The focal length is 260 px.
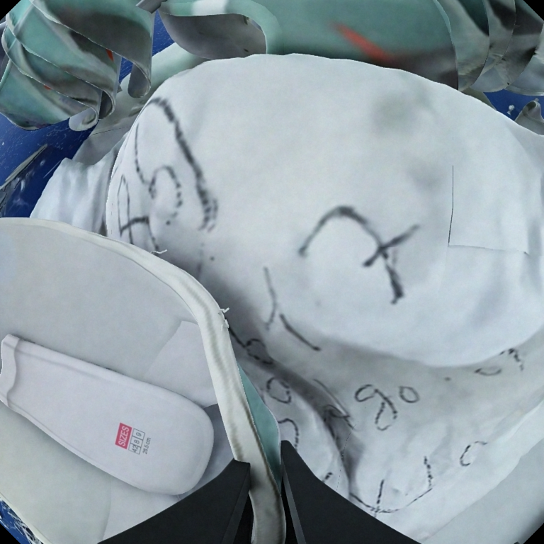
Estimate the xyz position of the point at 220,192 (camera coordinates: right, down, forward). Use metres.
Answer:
(-0.021, -0.032, 0.098)

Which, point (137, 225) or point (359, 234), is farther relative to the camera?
point (137, 225)

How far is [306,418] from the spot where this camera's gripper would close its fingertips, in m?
0.068

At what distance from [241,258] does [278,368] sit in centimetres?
7.9

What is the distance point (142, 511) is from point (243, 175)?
0.209m

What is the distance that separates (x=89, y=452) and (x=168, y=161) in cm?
18.3

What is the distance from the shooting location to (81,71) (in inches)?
5.37

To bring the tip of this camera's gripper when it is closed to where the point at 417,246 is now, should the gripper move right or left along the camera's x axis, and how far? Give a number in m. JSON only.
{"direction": "right", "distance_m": 0.051}

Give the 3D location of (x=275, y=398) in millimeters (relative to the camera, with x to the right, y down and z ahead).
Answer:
(2, 83, 154)

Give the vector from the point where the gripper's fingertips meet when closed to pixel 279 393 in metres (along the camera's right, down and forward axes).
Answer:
(0.006, 0.006, 0.066)

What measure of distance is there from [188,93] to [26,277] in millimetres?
138

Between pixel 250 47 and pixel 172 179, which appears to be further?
pixel 250 47

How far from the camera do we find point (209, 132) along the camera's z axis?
8.5cm

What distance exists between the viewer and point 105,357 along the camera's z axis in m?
0.127

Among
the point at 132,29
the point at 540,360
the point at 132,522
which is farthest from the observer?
the point at 132,29

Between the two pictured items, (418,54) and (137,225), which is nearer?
(418,54)

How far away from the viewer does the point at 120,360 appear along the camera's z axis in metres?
0.129

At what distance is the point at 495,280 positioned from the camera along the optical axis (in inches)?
2.63

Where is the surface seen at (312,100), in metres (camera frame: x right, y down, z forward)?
(0.014, -0.058, 0.072)

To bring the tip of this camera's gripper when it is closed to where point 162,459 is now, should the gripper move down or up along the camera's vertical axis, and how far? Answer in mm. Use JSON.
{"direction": "down", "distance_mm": 48}

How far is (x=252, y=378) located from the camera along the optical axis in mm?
154

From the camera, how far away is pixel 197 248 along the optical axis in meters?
0.115

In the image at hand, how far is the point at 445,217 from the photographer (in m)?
0.071

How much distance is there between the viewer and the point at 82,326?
119 millimetres

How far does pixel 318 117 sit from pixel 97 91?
0.933 ft

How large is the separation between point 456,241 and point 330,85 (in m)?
0.068

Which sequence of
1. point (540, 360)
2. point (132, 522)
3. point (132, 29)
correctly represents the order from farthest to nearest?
point (132, 29) → point (132, 522) → point (540, 360)
